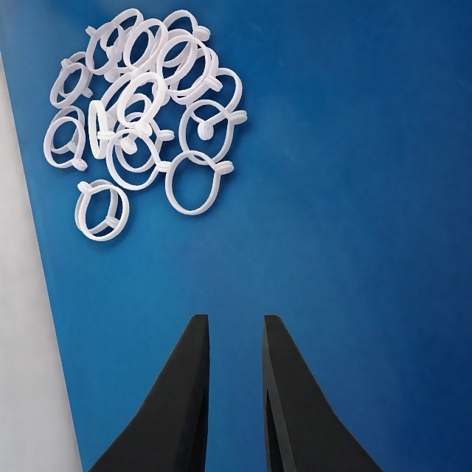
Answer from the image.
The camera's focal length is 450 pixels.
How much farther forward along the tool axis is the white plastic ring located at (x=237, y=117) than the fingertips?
~21.2 centimeters
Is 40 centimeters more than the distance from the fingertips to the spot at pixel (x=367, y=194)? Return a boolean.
true
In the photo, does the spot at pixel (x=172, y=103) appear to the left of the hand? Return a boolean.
true
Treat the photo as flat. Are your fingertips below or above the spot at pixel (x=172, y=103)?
below
